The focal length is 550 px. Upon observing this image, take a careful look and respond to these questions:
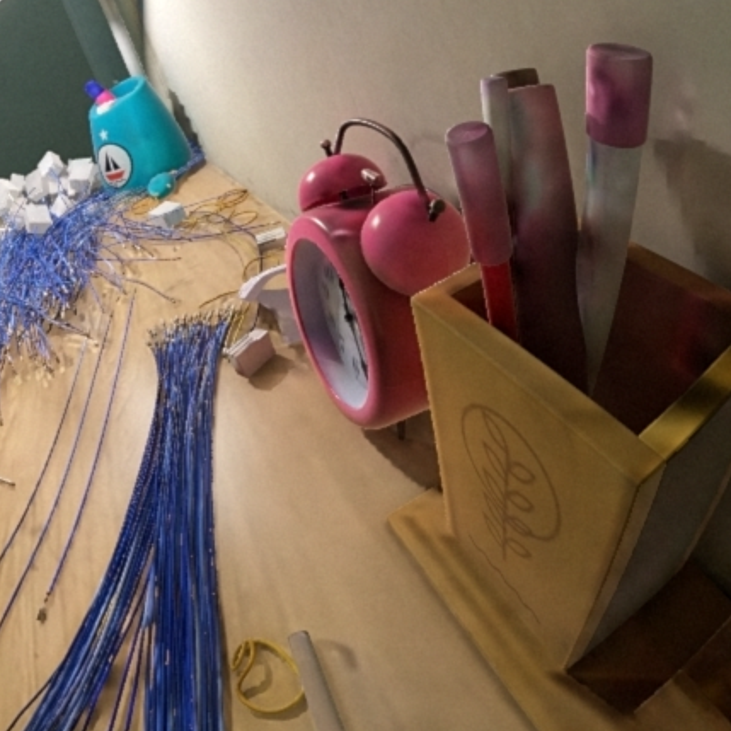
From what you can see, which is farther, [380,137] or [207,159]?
[207,159]

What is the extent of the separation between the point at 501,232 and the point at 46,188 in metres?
0.645

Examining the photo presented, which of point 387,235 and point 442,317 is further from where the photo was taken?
point 387,235

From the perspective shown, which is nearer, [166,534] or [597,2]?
[597,2]

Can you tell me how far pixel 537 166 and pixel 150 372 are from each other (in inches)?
11.04

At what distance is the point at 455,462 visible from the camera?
0.531 feet

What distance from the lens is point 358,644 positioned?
183mm

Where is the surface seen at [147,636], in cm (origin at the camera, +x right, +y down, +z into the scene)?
(-8.4, 11.4, 19.5)

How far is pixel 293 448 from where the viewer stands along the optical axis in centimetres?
26.1

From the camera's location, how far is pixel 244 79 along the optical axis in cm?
35.1

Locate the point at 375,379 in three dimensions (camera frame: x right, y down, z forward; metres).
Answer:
(0.004, 0.005, 0.201)

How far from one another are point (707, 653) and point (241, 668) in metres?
0.157

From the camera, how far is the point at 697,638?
5.83 inches

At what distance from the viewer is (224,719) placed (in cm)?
16.6

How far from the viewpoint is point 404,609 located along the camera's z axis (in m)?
0.191

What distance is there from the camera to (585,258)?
122mm

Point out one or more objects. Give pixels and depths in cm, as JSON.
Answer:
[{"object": "wooden desk organizer", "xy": [634, 622], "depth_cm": 15.9}, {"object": "pink alarm clock", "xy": [348, 249], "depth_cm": 19.2}]

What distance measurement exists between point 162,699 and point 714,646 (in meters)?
0.182
